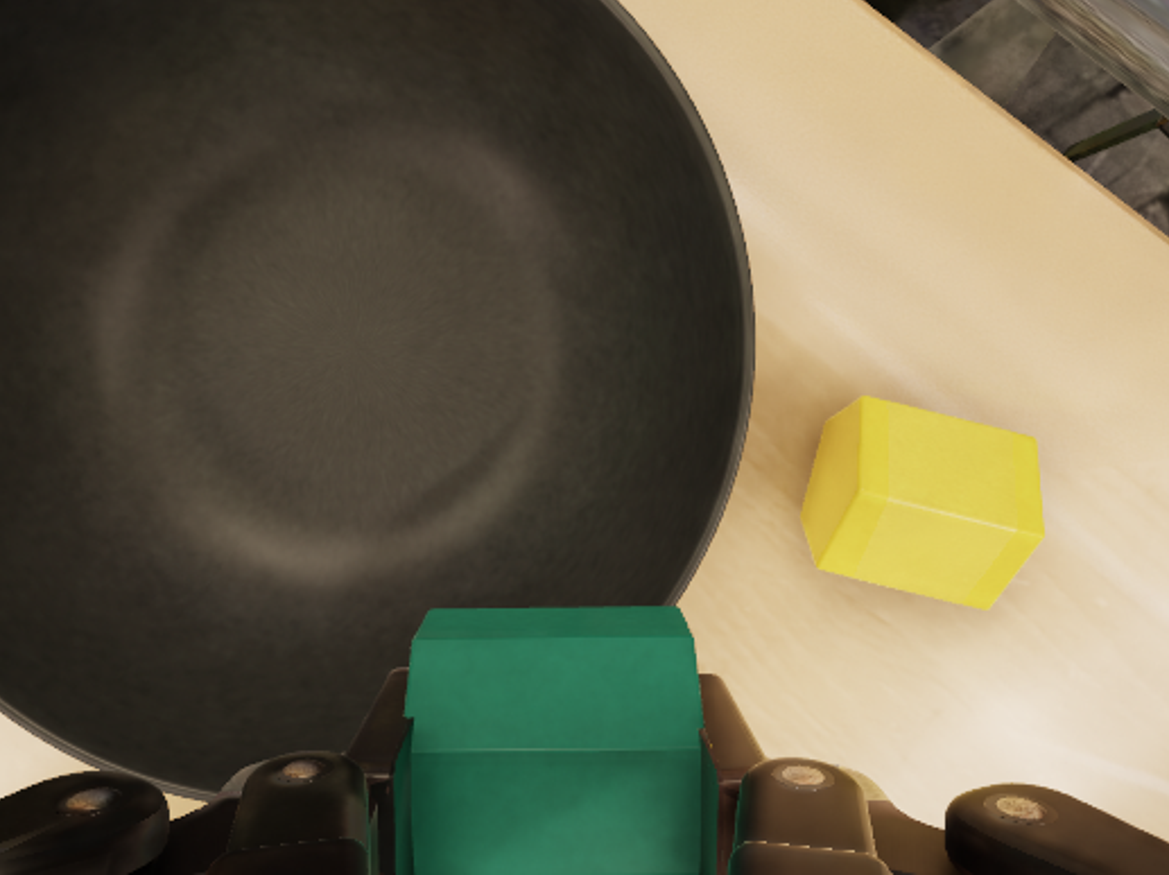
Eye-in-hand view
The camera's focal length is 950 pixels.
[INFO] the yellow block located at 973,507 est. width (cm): 5
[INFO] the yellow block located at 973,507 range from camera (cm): 20
